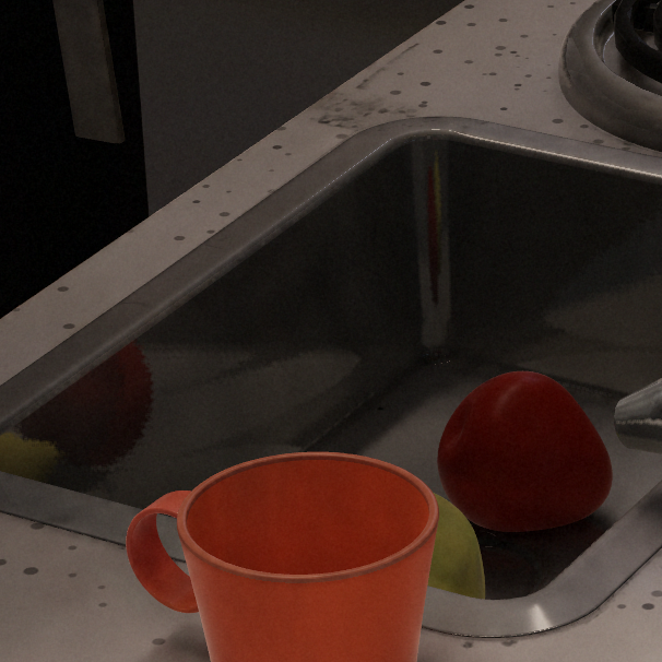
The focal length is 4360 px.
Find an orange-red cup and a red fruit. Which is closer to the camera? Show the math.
Orange-red cup: pixel (298, 538), depth ≈ 99.1 cm
Red fruit: pixel (529, 426), depth ≈ 114.9 cm
Comparison: 99.1 < 114.9
Closer to the camera: orange-red cup
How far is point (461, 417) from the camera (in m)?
1.163
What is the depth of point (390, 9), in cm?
279.3
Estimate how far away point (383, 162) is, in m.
1.232
